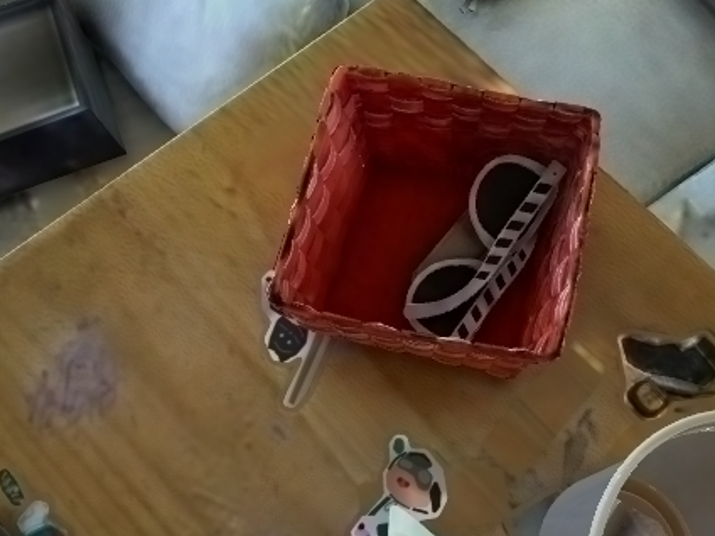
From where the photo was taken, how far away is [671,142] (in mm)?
1019

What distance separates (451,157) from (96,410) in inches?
9.53

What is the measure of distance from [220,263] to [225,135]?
0.085 meters

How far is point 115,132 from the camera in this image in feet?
3.506

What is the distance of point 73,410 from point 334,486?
14.5 centimetres

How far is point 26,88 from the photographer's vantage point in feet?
3.316

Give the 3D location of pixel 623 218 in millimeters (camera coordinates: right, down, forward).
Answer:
(168, -31, 369)

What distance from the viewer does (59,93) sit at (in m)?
0.999

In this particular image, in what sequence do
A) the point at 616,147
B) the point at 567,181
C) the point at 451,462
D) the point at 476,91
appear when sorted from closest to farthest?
1. the point at 476,91
2. the point at 451,462
3. the point at 567,181
4. the point at 616,147

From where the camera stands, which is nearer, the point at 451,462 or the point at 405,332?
the point at 405,332

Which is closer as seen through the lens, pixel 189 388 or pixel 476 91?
pixel 476 91

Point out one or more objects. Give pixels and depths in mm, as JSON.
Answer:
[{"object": "white sunglasses", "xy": [506, 213], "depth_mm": 342}]

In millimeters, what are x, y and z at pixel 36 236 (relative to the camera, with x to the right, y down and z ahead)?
(-180, -16, 383)

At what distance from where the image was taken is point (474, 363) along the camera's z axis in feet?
1.044

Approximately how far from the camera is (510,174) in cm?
34.1

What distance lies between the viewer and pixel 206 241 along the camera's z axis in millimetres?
377

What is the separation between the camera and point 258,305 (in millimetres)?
361

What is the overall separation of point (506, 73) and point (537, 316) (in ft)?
2.903
